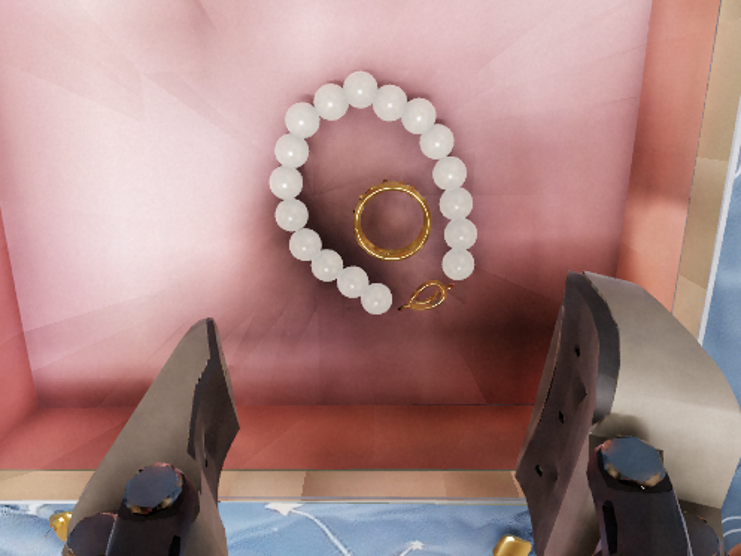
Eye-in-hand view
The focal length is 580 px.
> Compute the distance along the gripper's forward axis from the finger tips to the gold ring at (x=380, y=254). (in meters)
0.043 m ahead.
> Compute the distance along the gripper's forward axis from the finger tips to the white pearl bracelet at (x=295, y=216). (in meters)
0.048 m ahead.
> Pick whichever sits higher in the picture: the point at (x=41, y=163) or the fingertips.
The point at (x=41, y=163) is higher in the picture.
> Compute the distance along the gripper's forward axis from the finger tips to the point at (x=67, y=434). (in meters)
0.016 m ahead.
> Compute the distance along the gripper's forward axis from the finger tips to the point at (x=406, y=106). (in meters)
0.062 m ahead.
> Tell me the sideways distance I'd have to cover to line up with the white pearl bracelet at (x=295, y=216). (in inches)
Roughly 1.0 in left for the white pearl bracelet at (x=295, y=216).
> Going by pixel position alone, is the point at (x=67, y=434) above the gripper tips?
No.
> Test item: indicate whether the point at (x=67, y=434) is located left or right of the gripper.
It's left for the point at (x=67, y=434).
